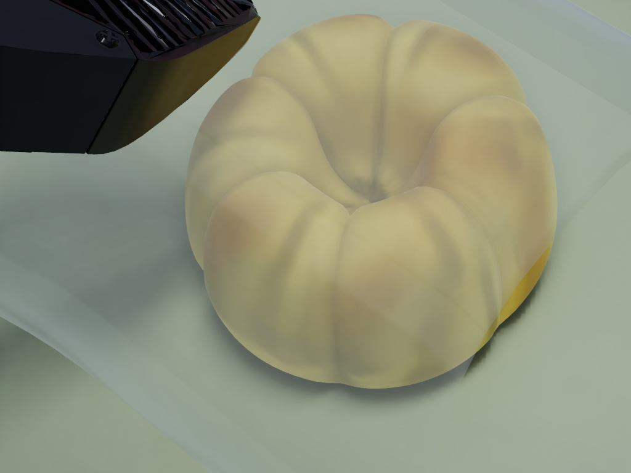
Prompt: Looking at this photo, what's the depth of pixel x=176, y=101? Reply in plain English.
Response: 313 mm from the camera.

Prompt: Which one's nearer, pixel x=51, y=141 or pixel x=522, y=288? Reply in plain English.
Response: I'd say pixel x=51, y=141.

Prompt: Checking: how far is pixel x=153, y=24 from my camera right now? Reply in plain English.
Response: Its depth is about 294 mm.

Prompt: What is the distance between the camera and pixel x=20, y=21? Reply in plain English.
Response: 273 mm or so.

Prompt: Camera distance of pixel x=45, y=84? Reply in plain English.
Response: About 278 mm.

